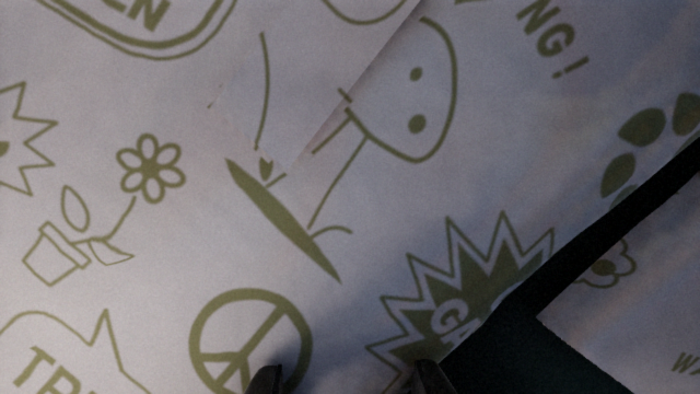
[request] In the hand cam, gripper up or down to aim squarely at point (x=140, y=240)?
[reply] up
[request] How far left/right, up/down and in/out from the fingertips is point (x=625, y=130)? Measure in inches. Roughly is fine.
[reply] right by 2, up by 2, forward by 1
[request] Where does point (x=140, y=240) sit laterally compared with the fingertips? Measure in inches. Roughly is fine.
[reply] left by 2
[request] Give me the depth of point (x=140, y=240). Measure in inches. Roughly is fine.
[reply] 4
